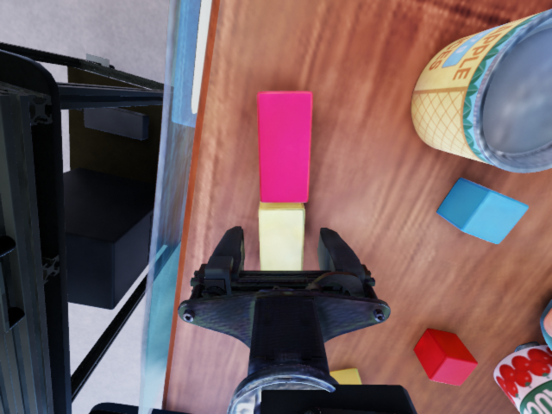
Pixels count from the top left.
Distance of the point at 513,117 from the lens?
Answer: 118 mm
Ranking the blue block @ 467,210 and the point at 259,123 by distance from the camera, which comes out farther?
Answer: the blue block @ 467,210
Please identify which of the point at 316,165 and the long red block @ 278,185 is nearest the camera.
Answer: the long red block @ 278,185
From the camera's point of view, which is nearer: the point at 535,124 or the point at 473,319?
Answer: the point at 535,124
Now determine: the point at 449,64 or the point at 305,327, which is farther from the camera?
Answer: the point at 449,64
Please give distance of the point at 513,117 from the point at 316,165.
Answer: 100 mm
Estimate, in the real 3D scene, the distance from the blue block @ 467,210 to the long red block @ 278,185.
Answer: 120 mm
